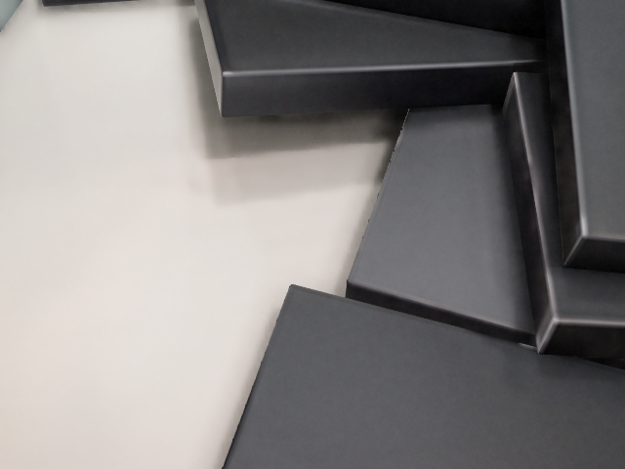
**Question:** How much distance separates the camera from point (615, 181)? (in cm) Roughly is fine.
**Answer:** Depth: 21 cm.

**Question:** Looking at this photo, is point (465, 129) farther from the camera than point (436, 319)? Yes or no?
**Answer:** Yes.

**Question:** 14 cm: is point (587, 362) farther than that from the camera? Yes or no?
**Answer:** Yes.

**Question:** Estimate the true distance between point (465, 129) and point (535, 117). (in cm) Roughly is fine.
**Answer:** Close to 3 cm.

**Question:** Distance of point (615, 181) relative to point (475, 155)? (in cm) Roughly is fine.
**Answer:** approx 6 cm

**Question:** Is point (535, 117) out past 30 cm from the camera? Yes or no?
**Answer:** No.

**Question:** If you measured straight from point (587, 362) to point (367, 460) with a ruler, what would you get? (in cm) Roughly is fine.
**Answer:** About 7 cm.

